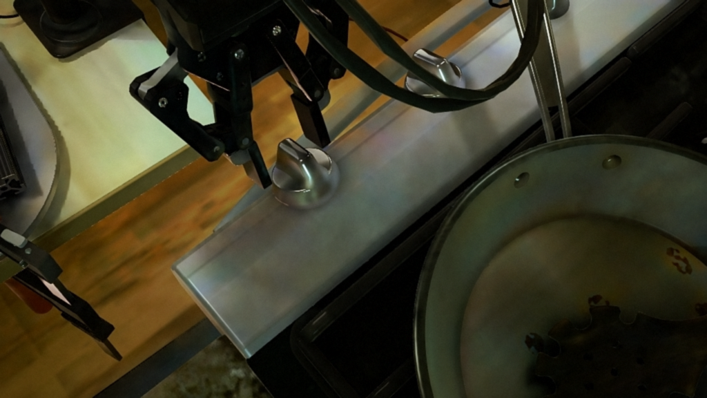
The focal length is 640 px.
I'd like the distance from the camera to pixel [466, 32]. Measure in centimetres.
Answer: approx. 168.0cm
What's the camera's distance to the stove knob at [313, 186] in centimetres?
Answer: approx. 43.7cm
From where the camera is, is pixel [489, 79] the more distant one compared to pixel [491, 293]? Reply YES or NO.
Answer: YES
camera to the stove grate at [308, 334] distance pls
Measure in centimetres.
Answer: approx. 40.7cm
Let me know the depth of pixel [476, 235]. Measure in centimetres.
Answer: approx. 40.8cm
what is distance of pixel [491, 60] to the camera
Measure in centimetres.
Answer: approx. 50.6cm
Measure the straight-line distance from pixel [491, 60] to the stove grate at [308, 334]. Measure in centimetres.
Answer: approx. 25.8cm
